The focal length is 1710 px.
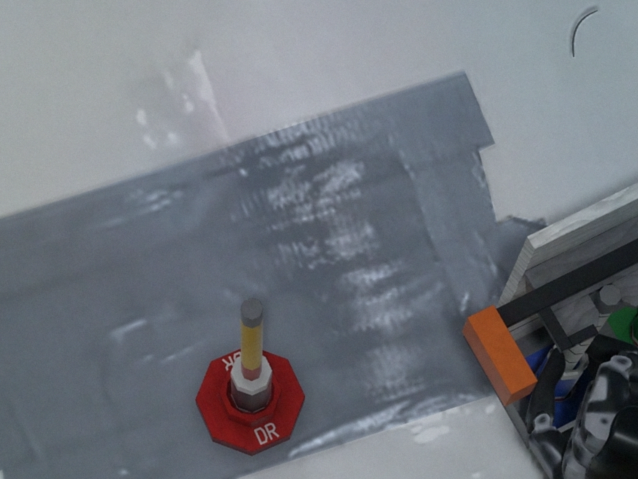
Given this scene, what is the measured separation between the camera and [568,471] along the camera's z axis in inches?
32.43

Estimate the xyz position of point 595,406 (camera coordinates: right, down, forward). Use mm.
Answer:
(128, 77, 793)

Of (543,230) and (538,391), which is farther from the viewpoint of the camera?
(538,391)

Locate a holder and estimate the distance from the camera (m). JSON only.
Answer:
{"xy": [227, 424], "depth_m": 0.935}

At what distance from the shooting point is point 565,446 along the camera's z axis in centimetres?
84.7

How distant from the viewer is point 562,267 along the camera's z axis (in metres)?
0.81

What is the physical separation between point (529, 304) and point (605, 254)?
0.05m

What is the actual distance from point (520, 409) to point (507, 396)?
0.16 metres

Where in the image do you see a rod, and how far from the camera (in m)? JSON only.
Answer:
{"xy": [244, 386], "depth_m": 0.886}

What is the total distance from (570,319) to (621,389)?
40 mm

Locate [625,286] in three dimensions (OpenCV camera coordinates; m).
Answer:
(0.145, 0.022, 0.809)

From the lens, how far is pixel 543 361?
945 millimetres

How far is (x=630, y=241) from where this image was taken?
817mm

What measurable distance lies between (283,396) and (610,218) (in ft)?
0.76

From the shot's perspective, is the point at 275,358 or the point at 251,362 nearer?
the point at 251,362

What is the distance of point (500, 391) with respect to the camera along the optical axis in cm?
78.8

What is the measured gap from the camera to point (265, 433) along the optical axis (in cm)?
93.4

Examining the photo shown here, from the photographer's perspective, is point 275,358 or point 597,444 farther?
point 275,358

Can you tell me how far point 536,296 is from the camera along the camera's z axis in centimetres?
80.1
